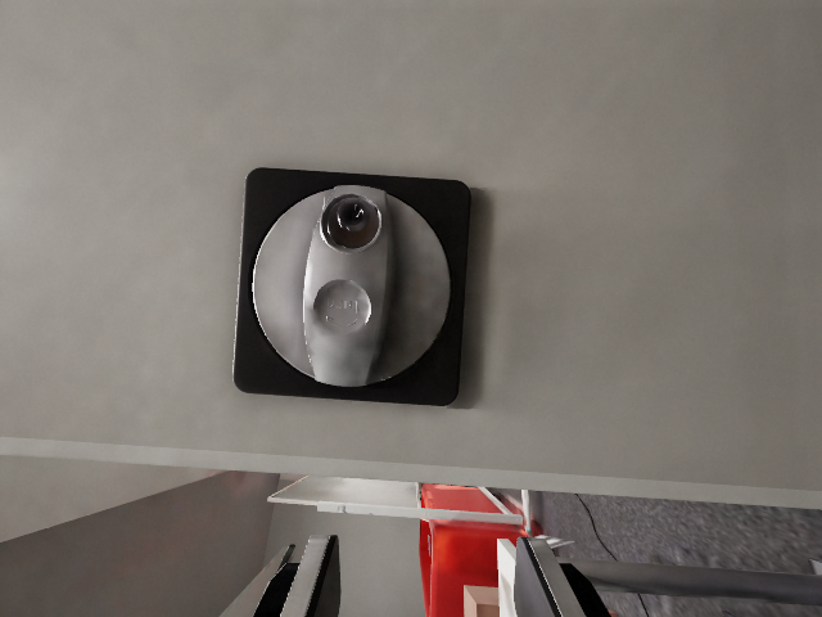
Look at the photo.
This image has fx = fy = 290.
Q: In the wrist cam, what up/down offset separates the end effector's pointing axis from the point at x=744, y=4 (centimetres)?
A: 17.9 cm up.
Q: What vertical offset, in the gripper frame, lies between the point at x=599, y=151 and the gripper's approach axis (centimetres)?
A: 12.2 cm up.
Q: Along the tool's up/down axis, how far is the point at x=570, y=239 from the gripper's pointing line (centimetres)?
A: 8.8 cm up.
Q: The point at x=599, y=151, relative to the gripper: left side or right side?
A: Right.
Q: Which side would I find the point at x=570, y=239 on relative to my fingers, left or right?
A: Right.
